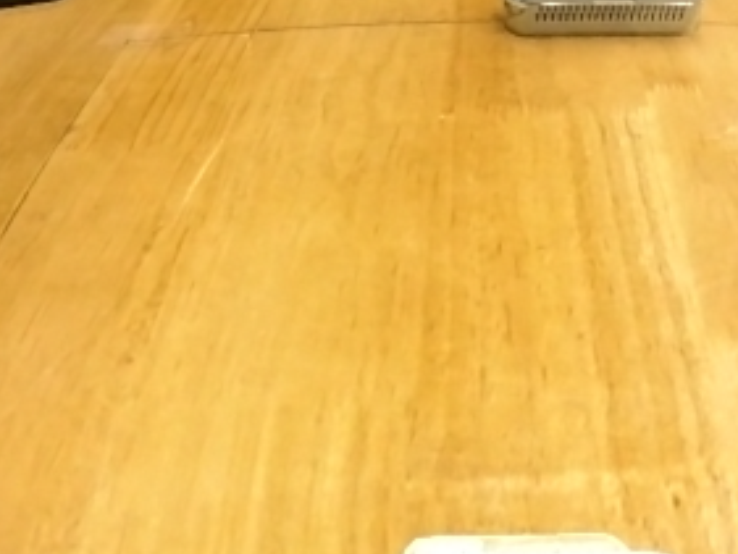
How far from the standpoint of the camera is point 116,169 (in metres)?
0.278

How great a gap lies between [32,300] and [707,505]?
20.3 cm

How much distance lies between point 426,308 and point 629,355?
57mm

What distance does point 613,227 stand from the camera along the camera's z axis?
8.96 inches

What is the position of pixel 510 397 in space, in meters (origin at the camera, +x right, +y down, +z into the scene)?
(0.035, 0.030, 0.190)

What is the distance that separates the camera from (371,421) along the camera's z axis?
0.190 meters

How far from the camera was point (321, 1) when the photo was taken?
358 millimetres

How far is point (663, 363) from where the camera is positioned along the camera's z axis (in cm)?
19.0

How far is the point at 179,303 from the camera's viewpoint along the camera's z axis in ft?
0.743

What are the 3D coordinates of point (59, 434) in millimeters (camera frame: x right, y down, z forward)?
(-84, 42, 197)

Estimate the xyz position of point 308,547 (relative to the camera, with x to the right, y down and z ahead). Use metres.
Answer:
(-0.015, 0.061, 0.168)

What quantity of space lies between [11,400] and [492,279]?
143 millimetres

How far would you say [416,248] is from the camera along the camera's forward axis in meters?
0.231

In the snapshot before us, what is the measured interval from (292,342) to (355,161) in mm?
80

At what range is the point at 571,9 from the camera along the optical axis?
30.0 cm

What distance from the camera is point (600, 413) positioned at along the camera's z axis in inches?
7.19

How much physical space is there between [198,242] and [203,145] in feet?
0.175
